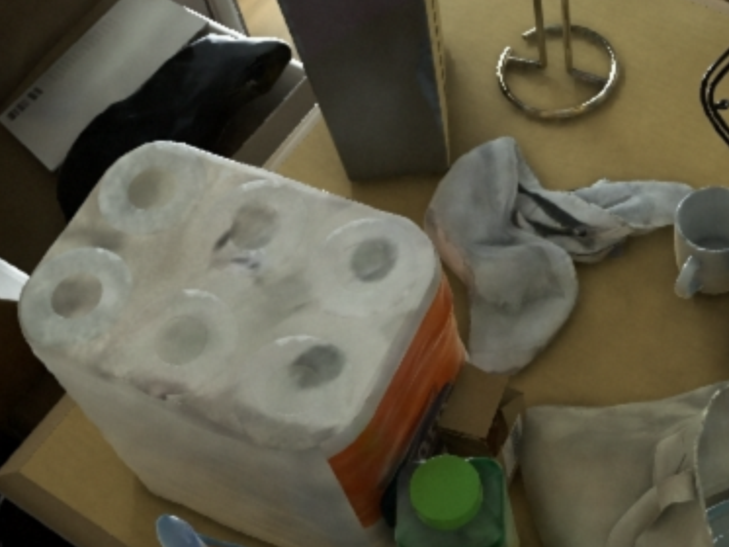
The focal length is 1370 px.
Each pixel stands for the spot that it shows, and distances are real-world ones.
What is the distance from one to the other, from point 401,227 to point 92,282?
0.818ft

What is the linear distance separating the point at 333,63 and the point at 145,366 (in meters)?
0.401

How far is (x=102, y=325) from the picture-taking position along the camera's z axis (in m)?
1.079

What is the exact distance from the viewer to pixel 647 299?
1.340 meters

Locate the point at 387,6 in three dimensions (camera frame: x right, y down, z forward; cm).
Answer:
(2.2, -24.2, 124.7)

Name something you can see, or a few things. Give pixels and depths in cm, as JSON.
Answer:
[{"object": "metal bin", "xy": [395, 84], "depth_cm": 134.2}]

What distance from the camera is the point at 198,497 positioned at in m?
1.246

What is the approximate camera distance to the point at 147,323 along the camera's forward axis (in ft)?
3.517

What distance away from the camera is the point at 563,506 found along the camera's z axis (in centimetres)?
118.0

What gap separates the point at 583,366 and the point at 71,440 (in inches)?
20.07

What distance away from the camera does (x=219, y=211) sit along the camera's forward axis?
1119 mm

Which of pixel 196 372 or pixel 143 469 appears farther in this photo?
pixel 143 469

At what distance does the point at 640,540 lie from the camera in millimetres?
1111

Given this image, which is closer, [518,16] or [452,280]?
[452,280]

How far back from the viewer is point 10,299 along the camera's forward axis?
1410 mm

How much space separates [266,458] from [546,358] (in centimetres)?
39.1

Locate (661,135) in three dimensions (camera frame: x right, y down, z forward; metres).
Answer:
(0.316, -0.147, 1.445)

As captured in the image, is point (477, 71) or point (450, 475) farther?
point (477, 71)
